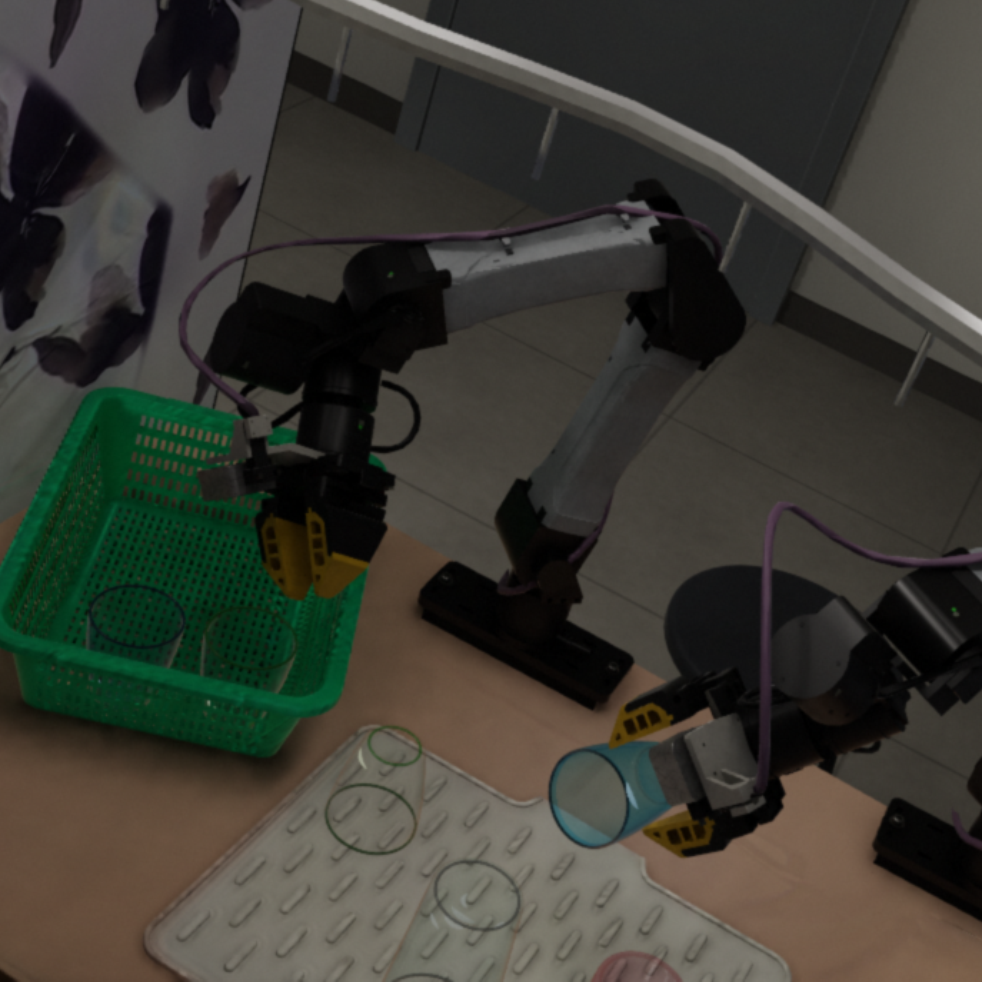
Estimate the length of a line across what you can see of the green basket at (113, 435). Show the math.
True size: about 27.5 cm
Opposite edges: (15, 533), (359, 610)
Apparent size = sqrt((359 - 15)^2 + (610 - 533)^2) = 353 px
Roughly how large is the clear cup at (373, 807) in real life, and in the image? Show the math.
True size: about 10.1 cm
Opposite edges: (362, 853), (394, 724)
Apparent size = sqrt((394 - 362)^2 + (853 - 724)^2) = 133 px
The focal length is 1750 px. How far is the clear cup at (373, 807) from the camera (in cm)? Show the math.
Depth = focal length * true size / apparent size = 1750 * 10.1 / 133 = 132.9 cm
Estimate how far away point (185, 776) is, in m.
1.36
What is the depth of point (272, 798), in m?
1.37
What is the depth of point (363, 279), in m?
1.31
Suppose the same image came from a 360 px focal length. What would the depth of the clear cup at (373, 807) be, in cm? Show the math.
Depth = focal length * true size / apparent size = 360 * 10.1 / 133 = 27.3 cm
